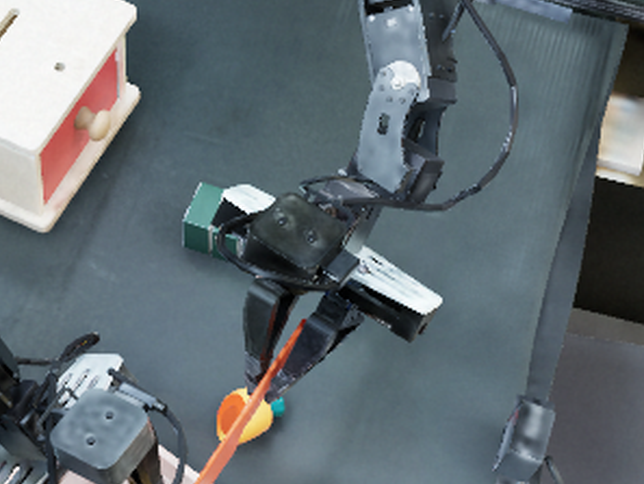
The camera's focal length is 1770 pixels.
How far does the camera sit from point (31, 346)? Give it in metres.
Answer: Close to 1.3 m.
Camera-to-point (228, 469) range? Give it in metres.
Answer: Its depth is about 1.3 m.
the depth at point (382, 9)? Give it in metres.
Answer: 1.1 m, roughly.
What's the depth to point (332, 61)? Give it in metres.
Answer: About 1.5 m from the camera.
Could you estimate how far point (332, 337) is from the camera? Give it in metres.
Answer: 1.1 m.
